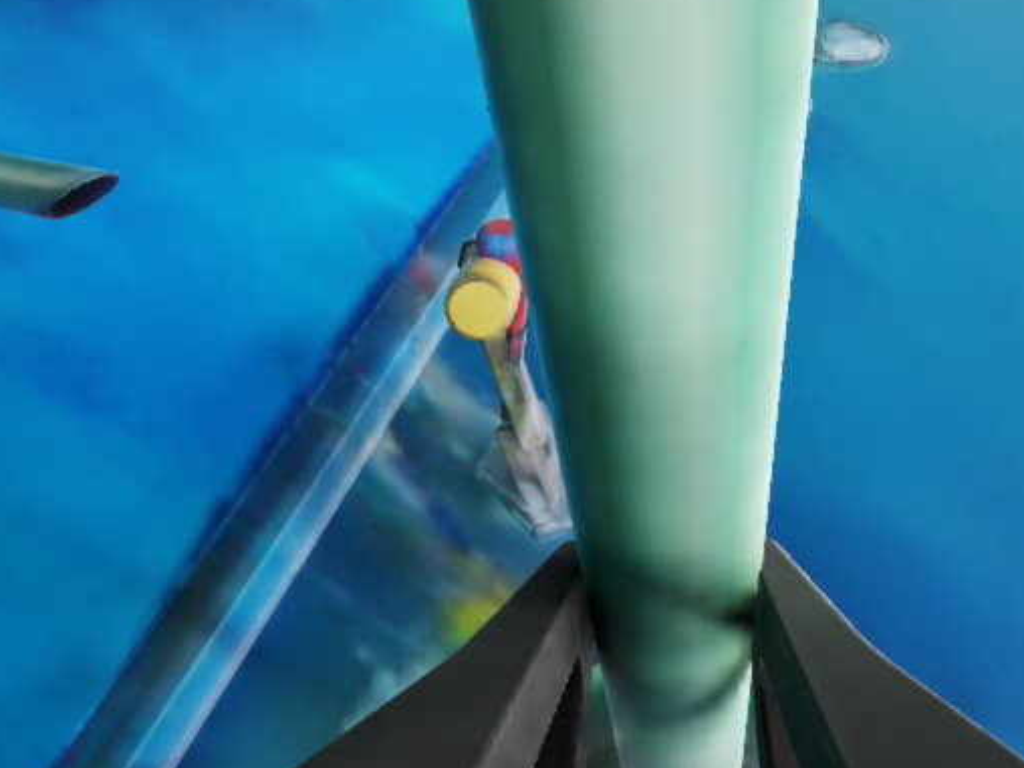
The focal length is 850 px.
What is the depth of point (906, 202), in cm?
41.0
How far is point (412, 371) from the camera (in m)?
0.342
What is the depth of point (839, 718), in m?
0.063
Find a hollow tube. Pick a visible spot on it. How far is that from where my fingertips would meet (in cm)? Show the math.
Where the fingertips would meet: pixel (669, 577), depth ≈ 11.2 cm
Hollow tube: pixel (9, 192), depth ≈ 31.1 cm
Ahead = object depth − fingertip depth = 31.1 − 11.2 = 19.9 cm
Right of the fingertips ≈ -23.3 cm
Down from the fingertips ≈ -8.9 cm
Total distance = √(ahead² + right² + down²) = √(19.9² + (-23.3)² + (-8.9)²) = 31.9 cm
